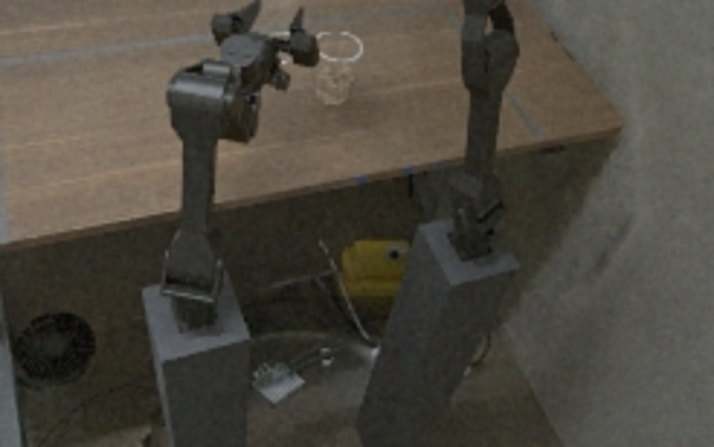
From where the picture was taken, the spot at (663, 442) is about 1.63 meters away.
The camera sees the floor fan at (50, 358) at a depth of 1.92 meters.
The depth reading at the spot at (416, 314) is 1.41 meters.
